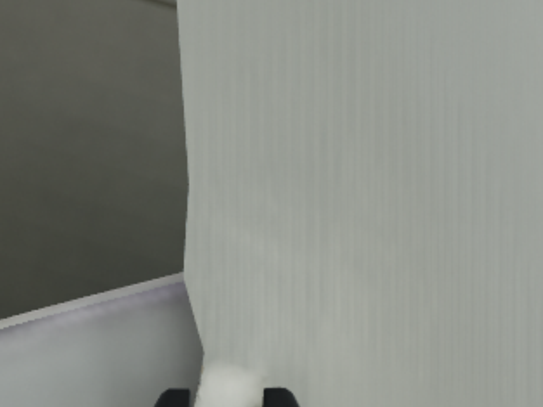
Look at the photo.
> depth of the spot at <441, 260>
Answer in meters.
0.125
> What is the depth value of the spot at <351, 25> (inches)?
4.8
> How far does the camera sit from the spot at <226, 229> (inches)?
4.7
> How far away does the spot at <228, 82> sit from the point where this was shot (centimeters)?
11.9
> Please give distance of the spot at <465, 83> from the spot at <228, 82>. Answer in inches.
1.2
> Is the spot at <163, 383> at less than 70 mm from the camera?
No.
